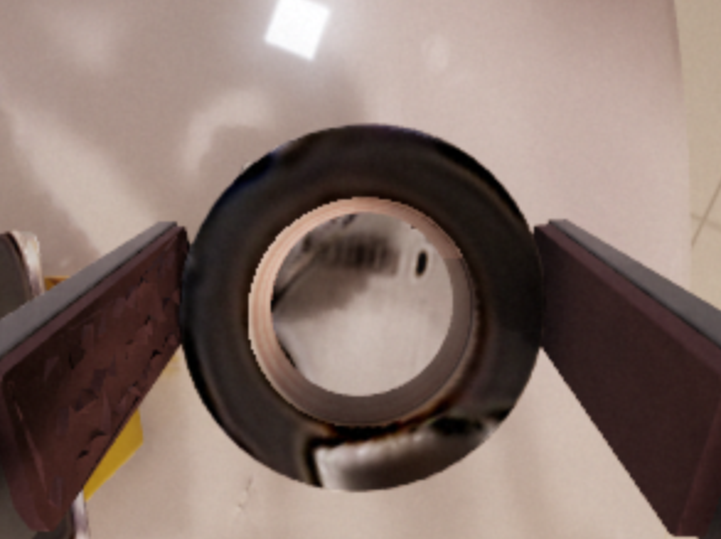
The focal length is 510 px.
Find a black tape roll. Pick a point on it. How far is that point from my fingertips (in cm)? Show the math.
Where the fingertips would meet: at (361, 272), depth ≈ 9.8 cm
Black tape roll: at (330, 173), depth ≈ 8.6 cm
Ahead = object depth - fingertip depth = 8.6 - 9.8 = -1.2 cm
Right of the fingertips ≈ -0.5 cm
Down from the fingertips ≈ -1.6 cm
Total distance = √(ahead² + right² + down²) = √((-1.2)² + (-0.5)² + (-1.6)²) = 2.1 cm
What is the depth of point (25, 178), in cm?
15.4
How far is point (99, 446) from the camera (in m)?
0.062
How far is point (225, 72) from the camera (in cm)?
15.0
